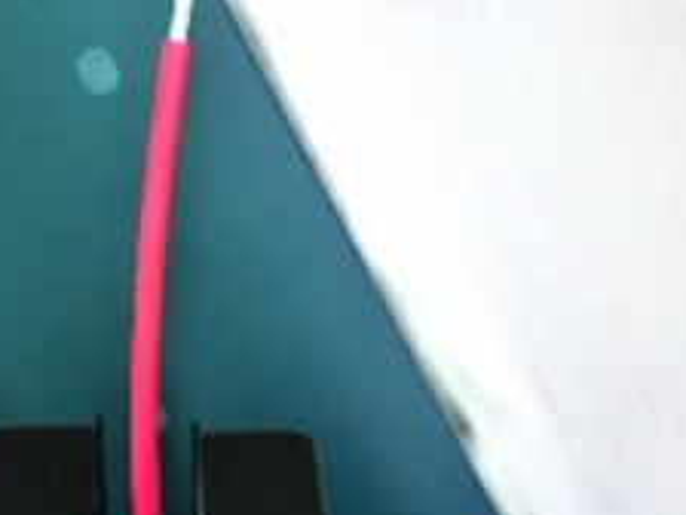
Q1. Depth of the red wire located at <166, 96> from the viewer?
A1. roughly 0.178 m

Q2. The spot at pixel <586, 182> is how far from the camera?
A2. roughly 0.193 m

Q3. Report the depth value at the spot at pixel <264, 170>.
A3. roughly 0.182 m

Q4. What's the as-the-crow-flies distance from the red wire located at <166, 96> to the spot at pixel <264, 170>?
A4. roughly 0.011 m

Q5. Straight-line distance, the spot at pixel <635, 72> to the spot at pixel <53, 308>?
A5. roughly 0.057 m

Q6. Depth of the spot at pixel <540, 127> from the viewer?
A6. roughly 0.193 m

